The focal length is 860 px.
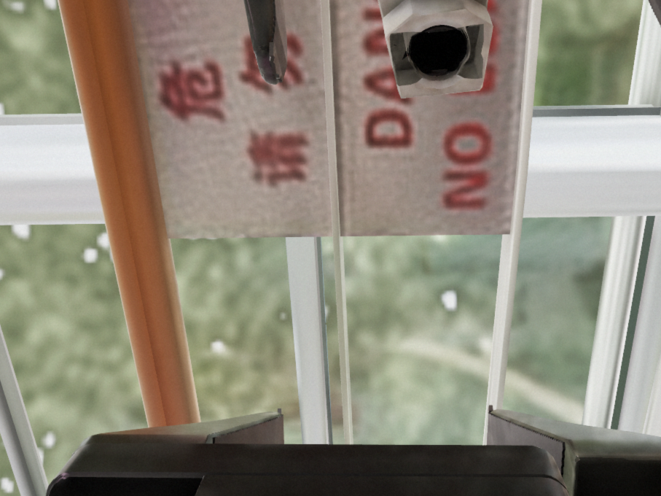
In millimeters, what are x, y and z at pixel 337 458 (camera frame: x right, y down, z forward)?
(1, 28, 114)

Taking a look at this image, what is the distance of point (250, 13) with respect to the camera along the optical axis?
0.587ft

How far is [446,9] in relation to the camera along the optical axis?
0.273 meters

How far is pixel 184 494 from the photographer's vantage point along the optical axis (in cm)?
11.1

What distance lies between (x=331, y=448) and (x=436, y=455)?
0.014m

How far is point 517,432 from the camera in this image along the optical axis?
0.504 feet

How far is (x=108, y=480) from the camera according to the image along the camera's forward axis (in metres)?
0.111

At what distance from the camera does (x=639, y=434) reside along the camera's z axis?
13.1cm

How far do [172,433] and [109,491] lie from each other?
1.8 cm

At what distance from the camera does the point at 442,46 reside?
30.2 cm

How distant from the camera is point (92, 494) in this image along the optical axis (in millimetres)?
112

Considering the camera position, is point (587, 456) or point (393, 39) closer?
point (587, 456)

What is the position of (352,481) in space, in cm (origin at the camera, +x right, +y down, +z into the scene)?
(0.3, 2.9, 10.7)

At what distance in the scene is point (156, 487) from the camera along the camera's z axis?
0.364 ft

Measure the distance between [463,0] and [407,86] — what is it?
3.3cm

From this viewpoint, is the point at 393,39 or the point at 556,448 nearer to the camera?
the point at 556,448

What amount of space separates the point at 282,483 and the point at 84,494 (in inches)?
1.04

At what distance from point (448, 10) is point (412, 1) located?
13 millimetres

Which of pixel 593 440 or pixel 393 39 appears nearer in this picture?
pixel 593 440

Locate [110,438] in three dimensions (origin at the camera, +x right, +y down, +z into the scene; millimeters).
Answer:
(-32, 28, 126)
